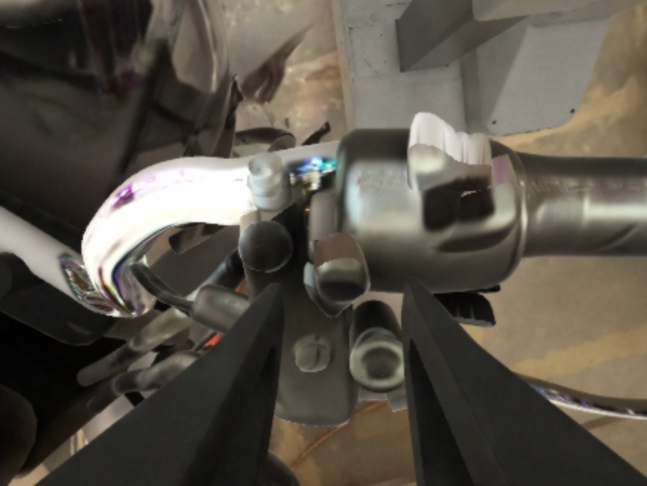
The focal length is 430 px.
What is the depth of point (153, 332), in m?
0.217
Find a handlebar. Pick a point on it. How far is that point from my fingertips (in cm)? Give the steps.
Where the fingertips would meet: at (342, 298), depth ~ 11.3 cm
Handlebar: at (332, 255), depth ~ 10.7 cm
Ahead = object depth - fingertip depth = 10.7 - 11.3 = -0.6 cm
Right of the fingertips ~ -0.3 cm
Down from the fingertips ~ -1.2 cm
Straight-line distance = sqrt(ahead**2 + right**2 + down**2) = sqrt((-0.6)**2 + (-0.3)**2 + (-1.2)**2) = 1.4 cm
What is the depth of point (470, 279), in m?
0.129
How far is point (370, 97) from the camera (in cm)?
104.5
